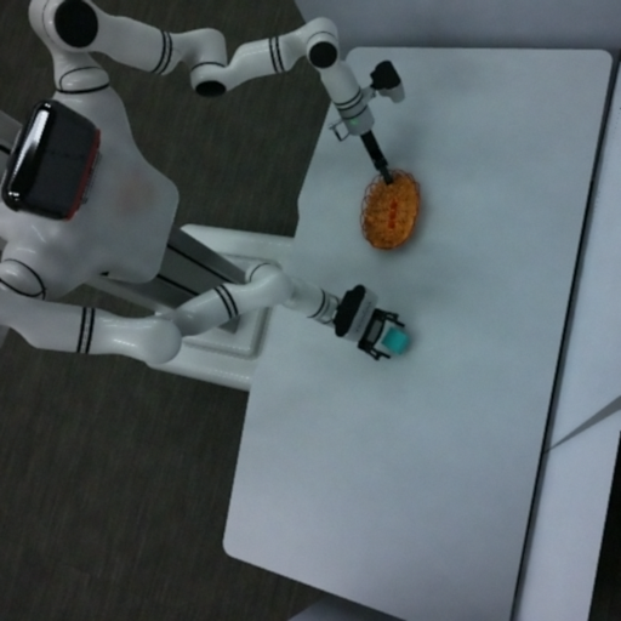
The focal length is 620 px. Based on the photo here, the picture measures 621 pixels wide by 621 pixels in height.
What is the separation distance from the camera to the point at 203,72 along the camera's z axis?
108.3 centimetres

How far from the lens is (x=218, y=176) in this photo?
2422 millimetres

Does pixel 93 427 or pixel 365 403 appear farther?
pixel 93 427

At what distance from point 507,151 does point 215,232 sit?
1.023 metres

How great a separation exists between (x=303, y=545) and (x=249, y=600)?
0.913 metres

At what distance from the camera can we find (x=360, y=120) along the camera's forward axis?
46.66 inches

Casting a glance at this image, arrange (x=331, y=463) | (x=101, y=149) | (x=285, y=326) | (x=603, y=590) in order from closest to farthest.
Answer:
1. (x=101, y=149)
2. (x=331, y=463)
3. (x=285, y=326)
4. (x=603, y=590)

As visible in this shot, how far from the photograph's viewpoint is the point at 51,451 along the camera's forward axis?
239.4 centimetres

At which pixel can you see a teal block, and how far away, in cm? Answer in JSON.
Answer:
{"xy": [389, 341], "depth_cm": 124.0}

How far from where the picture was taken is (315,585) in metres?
1.220

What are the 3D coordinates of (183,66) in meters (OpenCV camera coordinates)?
(-0.537, -1.036, 2.610)

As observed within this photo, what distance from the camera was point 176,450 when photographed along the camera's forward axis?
221.5 centimetres

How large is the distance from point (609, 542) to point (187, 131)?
6.837 ft

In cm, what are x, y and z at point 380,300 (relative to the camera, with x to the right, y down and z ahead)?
(14.8, -2.2, 130.8)

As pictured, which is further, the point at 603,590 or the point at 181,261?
the point at 603,590

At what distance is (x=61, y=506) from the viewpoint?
91.51 inches

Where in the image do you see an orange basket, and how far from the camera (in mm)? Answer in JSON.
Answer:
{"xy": [399, 199], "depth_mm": 1337}

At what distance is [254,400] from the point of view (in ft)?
4.438

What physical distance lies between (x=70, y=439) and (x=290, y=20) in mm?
1871
